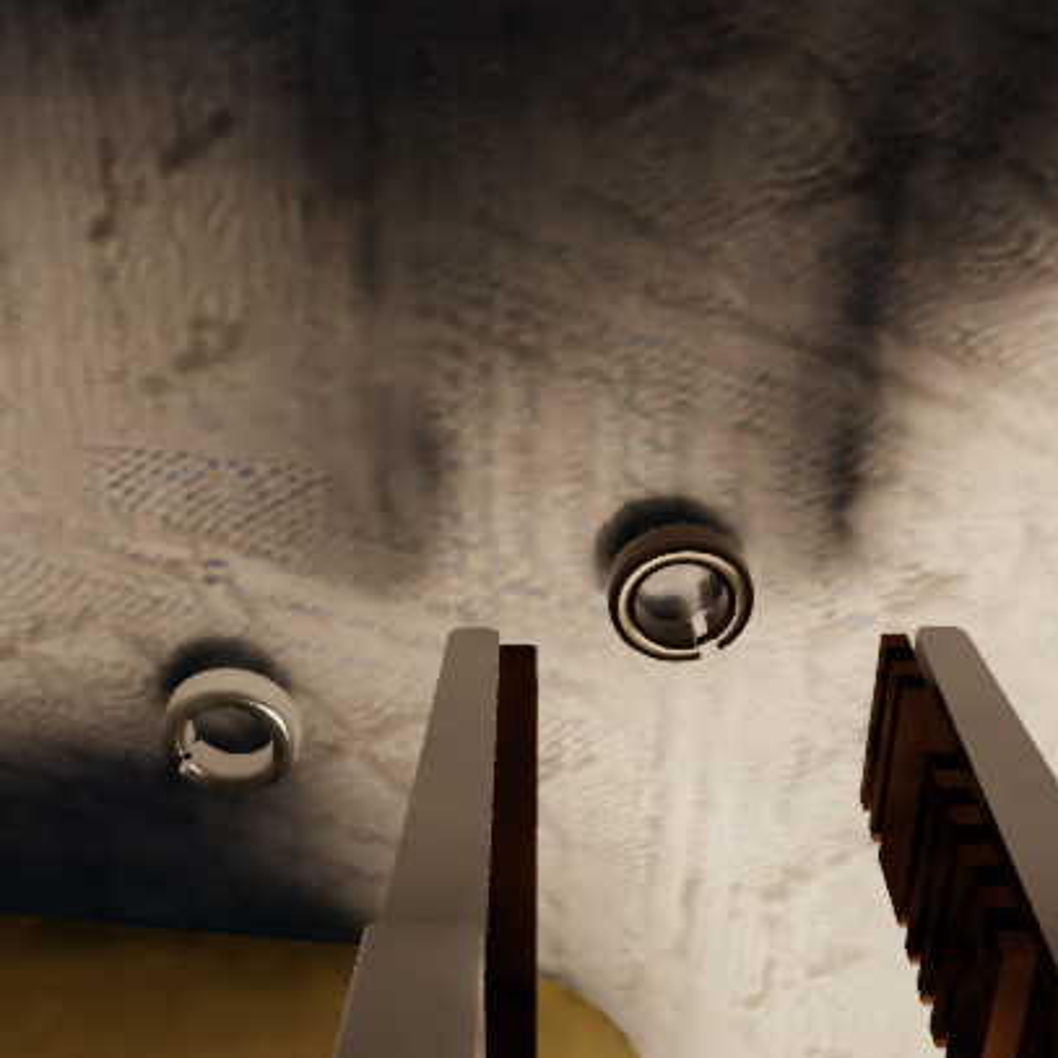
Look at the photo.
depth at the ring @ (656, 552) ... 13.1 cm
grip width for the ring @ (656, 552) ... 1.3 cm
